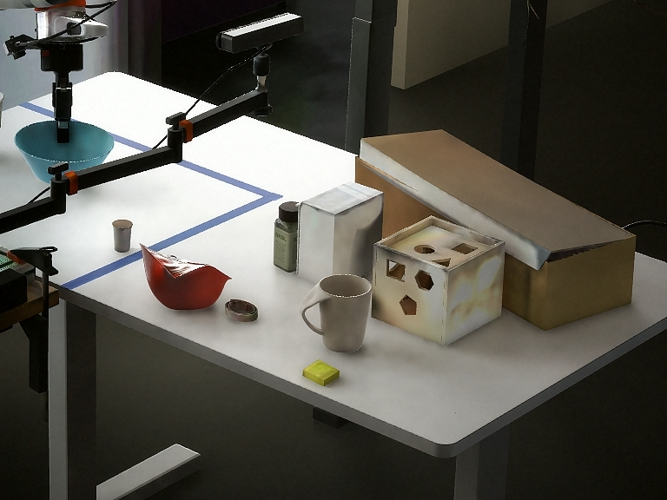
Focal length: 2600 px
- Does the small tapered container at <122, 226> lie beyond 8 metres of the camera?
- Nope
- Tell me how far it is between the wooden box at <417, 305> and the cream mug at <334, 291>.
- It comes to 0.13 metres.
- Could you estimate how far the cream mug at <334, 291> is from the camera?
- Maybe 4.04 metres.
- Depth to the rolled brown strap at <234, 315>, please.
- That's 4.10 metres.
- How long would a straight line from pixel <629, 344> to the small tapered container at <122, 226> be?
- Around 0.86 metres.
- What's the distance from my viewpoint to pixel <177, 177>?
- The depth is 4.61 metres.
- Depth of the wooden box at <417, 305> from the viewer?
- The depth is 4.06 metres.
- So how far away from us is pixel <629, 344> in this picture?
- Its depth is about 4.10 metres.
